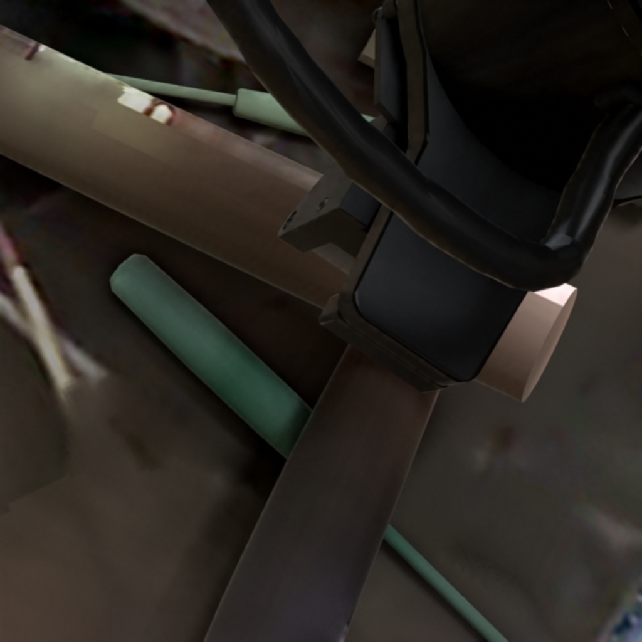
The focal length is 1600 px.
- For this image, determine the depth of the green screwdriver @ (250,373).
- 0.452m.
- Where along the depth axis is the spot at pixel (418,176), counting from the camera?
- 0.215m.
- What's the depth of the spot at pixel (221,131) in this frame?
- 0.435m.
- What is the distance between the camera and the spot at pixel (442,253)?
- 0.268m.
